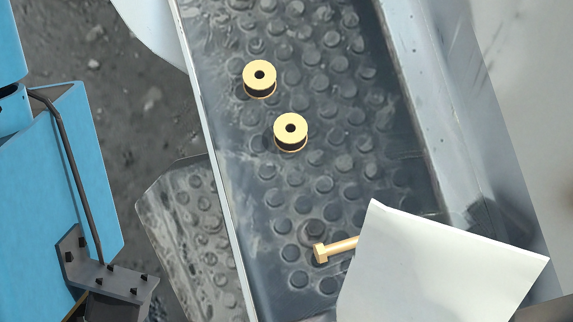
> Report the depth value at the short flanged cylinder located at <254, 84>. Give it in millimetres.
1317mm
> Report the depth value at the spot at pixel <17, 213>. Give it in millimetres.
720mm
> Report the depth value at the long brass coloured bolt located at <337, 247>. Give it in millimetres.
1265mm
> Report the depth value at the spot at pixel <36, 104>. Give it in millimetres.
785mm
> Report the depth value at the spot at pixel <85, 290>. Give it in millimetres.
778mm
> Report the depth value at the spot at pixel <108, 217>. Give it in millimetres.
816mm
